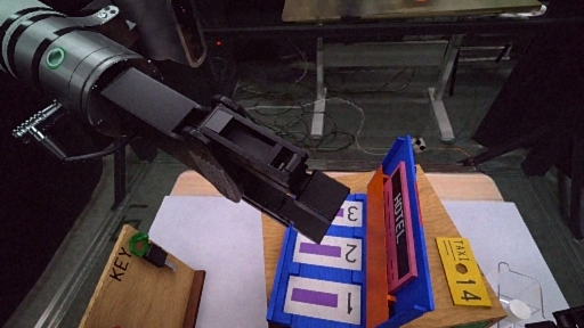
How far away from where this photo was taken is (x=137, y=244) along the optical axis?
1.473 ft

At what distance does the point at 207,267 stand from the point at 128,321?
0.618 ft

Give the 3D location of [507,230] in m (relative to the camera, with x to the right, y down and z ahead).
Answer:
(0.430, 0.133, 0.578)

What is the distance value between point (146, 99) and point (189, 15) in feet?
0.376

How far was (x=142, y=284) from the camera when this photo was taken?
1.443ft

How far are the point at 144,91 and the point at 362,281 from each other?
0.278 meters

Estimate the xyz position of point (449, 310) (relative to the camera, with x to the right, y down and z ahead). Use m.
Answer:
(0.162, 0.150, 0.296)

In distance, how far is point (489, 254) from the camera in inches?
21.60

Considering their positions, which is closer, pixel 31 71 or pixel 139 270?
pixel 31 71

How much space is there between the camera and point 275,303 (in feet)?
0.996

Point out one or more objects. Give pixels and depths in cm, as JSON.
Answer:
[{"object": "pink card", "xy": [403, 237], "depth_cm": 25.1}, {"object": "taxi ticket", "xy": [463, 287], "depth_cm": 30.5}, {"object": "key", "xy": [160, 260], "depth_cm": 46.9}]

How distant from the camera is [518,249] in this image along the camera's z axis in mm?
550

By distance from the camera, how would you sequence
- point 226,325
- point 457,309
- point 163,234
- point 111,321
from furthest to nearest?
point 163,234 > point 226,325 > point 111,321 > point 457,309

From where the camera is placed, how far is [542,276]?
0.514 m

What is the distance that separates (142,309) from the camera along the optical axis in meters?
0.430

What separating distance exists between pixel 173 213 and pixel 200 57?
49.7 centimetres

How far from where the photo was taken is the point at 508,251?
1.804ft
